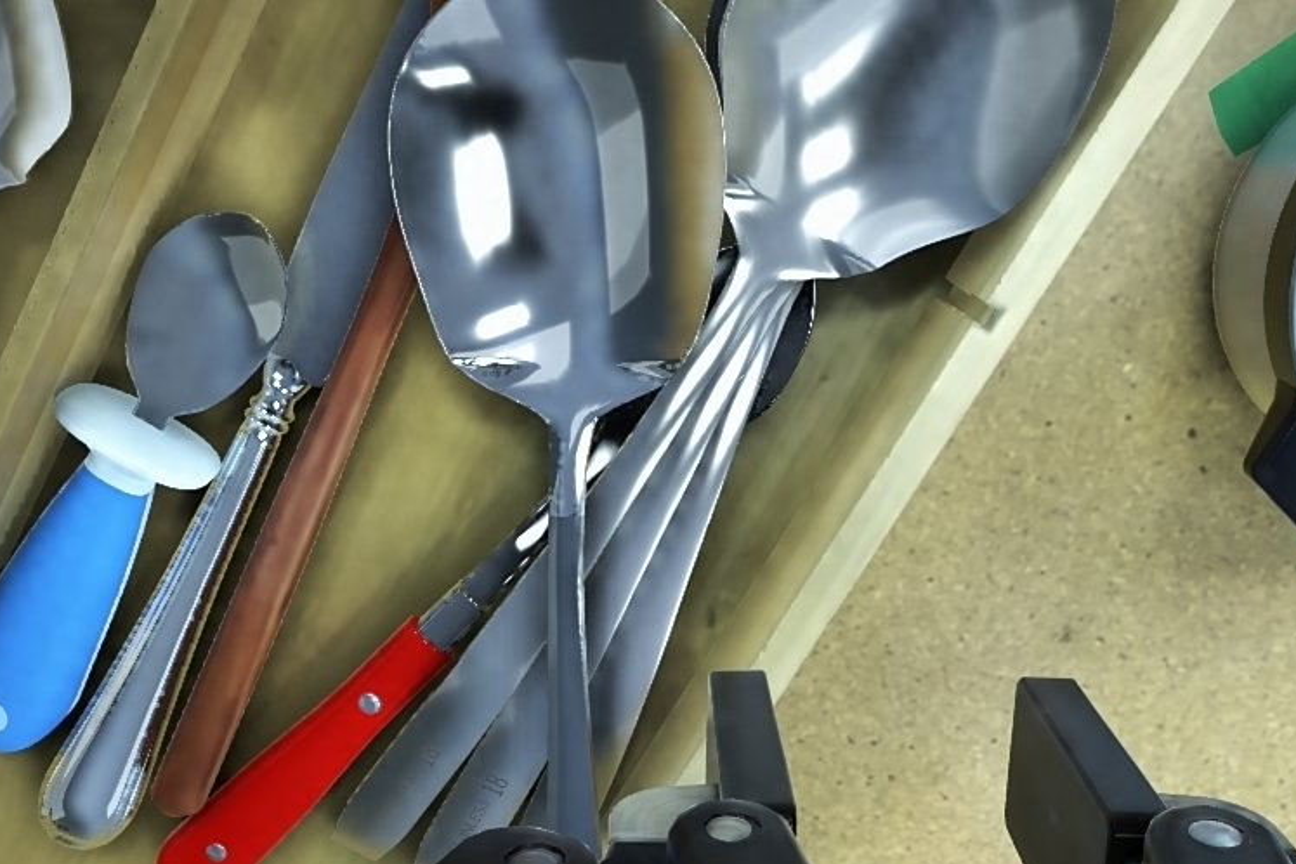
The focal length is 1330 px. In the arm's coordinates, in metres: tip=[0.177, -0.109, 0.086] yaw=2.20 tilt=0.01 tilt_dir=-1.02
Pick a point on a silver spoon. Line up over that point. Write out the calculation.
Silver spoon: pixel (601, 302)
Spot straight below the gripper: (821, 556)
Offset right in the image: about -0.042 m
Offset up in the image: about 0.043 m
Image right, in the arm's axes = (cos(yaw), sin(yaw)) = (cos(2.20), sin(2.20)) = (-0.589, 0.808)
Image up, in the arm's axes = (-sin(yaw), cos(yaw)) = (-0.808, -0.589)
Move = offset right * image right + offset up * image up = -0.042 * (-0.589, 0.808) + 0.043 * (-0.808, -0.589) = (-0.010, -0.059) m
Target = tip + move = (0.177, -0.109) + (-0.010, -0.059) = (0.167, -0.168) m
Length of the move = sqrt((-0.010)^2 + (-0.059)^2) = 0.060 m
Lined up before moving (within 0.02 m)? 0.060 >= 0.02, so no
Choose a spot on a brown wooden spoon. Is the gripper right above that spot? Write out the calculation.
Brown wooden spoon: pixel (328, 439)
Spot straight below the gripper: (821, 556)
Offset right in the image: about -0.095 m
Offset up in the image: about 0.014 m
Image right, in the arm's axes = (cos(yaw), sin(yaw)) = (cos(2.20), sin(2.20)) = (-0.589, 0.808)
Image up, in the arm's axes = (-sin(yaw), cos(yaw)) = (-0.808, -0.589)
Move = offset right * image right + offset up * image up = -0.095 * (-0.589, 0.808) + 0.014 * (-0.808, -0.589) = (0.045, -0.085) m
Target = tip + move = (0.177, -0.109) + (0.045, -0.085) = (0.222, -0.194) m
Length of the move = sqrt(0.045^2 + (-0.085)^2) = 0.096 m
Lined up (within 0.02 m)? 0.096 >= 0.02, so no
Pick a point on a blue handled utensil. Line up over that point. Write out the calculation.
Blue handled utensil: pixel (188, 356)
Spot straight below the gripper: (821, 556)
Offset right in the image: about -0.121 m
Offset up in the image: about 0.030 m
Image right, in the arm's axes = (cos(yaw), sin(yaw)) = (cos(2.20), sin(2.20)) = (-0.589, 0.808)
Image up, in the arm's axes = (-sin(yaw), cos(yaw)) = (-0.808, -0.589)
Move = offset right * image right + offset up * image up = -0.121 * (-0.589, 0.808) + 0.030 * (-0.808, -0.589) = (0.047, -0.115) m
Target = tip + move = (0.177, -0.109) + (0.047, -0.115) = (0.224, -0.224) m
Length of the move = sqrt(0.047^2 + (-0.115)^2) = 0.124 m
Lined up before moving (within 0.02 m)? 0.124 >= 0.02, so no
